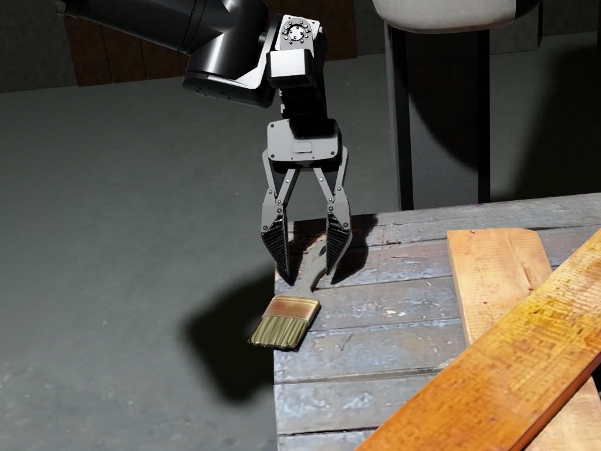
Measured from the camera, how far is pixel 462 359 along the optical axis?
88.8 centimetres

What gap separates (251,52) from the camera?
1124 mm

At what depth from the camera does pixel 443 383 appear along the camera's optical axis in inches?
33.86

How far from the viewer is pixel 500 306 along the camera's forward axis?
3.240 ft

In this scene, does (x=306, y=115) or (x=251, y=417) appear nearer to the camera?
(x=306, y=115)

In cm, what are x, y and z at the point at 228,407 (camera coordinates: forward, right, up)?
(220.8, -16.3, -41.0)

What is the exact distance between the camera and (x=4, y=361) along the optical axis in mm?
2450

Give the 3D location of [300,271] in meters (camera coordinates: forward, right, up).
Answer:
(1.127, 0.000, -0.053)

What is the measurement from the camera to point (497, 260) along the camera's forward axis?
106.7cm

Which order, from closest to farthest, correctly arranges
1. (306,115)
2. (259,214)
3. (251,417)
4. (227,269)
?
(306,115), (251,417), (227,269), (259,214)

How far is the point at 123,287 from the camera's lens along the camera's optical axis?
270.5cm

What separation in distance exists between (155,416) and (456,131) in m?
1.068

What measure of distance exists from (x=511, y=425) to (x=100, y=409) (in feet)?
5.222

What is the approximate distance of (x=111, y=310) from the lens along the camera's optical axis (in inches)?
102.62

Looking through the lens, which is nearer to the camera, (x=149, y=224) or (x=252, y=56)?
(x=252, y=56)

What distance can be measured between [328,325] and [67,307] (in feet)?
5.739

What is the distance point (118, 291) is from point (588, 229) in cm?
176.8
